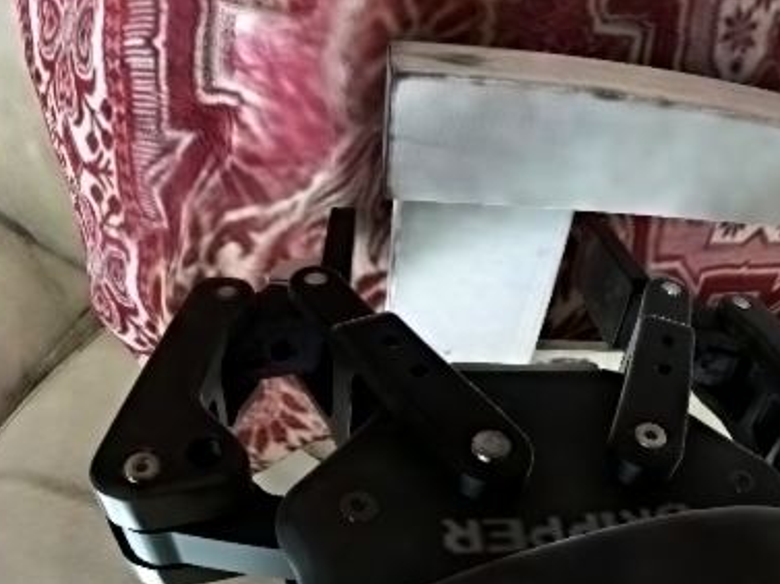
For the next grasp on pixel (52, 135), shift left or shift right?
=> left
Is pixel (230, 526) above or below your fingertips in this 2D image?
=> below
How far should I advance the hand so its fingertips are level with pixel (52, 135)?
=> 3.0 cm
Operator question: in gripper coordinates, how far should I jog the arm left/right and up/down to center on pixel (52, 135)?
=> left 14.8 cm; up 2.5 cm
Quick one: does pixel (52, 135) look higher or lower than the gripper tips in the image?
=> higher
